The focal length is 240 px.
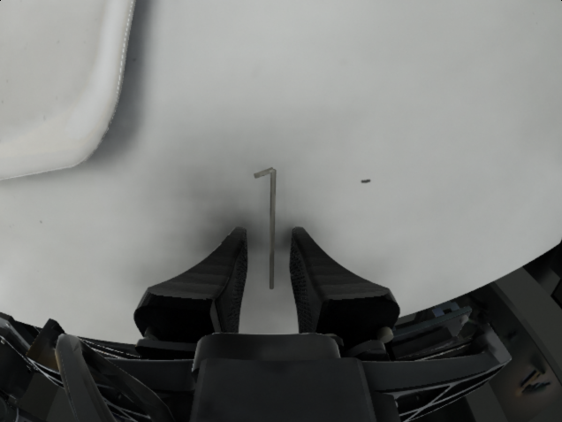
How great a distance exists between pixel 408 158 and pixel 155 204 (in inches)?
5.35

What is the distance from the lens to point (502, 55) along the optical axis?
0.082 m

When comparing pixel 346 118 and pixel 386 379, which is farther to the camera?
pixel 346 118

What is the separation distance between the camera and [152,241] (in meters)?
0.127

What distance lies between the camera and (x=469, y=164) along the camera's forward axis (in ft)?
0.381

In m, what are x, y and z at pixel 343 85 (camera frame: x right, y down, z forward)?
(0.028, -0.056, 0.096)

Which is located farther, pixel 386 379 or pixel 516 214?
pixel 516 214

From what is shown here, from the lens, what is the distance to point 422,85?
96 millimetres

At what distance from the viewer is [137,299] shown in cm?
14.9

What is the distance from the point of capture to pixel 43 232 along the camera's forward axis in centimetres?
12.0

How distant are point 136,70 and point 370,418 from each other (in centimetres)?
13.5

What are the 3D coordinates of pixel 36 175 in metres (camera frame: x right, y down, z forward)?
(-0.162, -0.024, 0.101)

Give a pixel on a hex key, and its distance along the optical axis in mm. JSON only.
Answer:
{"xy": [272, 210], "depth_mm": 119}

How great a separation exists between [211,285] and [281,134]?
72 millimetres

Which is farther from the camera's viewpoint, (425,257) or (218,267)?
(425,257)

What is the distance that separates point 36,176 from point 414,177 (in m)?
0.237

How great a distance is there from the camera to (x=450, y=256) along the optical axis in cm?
14.8

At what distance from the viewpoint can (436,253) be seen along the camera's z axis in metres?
0.145
